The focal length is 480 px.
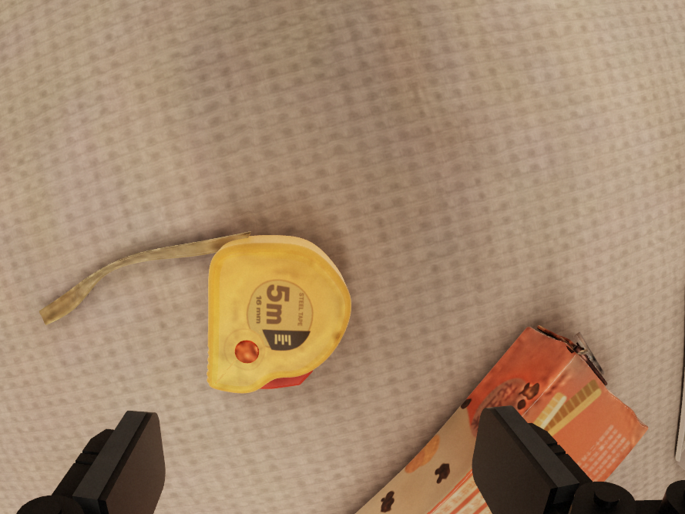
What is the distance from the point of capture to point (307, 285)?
212 mm

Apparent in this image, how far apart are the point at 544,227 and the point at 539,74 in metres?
0.085

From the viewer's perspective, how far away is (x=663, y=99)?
25.2cm

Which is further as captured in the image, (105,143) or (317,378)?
(317,378)

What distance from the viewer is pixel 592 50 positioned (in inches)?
9.54

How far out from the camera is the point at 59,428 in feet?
0.831

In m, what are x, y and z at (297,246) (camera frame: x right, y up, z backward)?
(-0.020, 0.005, -0.213)

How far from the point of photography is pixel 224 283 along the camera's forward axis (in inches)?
8.20

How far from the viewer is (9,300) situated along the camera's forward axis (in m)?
0.236

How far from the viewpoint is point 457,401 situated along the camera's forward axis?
272 mm

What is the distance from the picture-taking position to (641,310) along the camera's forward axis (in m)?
0.275

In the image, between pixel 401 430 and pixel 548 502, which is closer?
pixel 548 502

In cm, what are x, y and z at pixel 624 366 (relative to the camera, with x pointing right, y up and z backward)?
(18.9, -7.2, -28.2)

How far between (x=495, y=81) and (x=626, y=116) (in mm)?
91

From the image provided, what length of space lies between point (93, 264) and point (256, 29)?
0.499 feet

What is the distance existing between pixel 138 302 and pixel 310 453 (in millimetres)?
132

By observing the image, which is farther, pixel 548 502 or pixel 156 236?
pixel 156 236
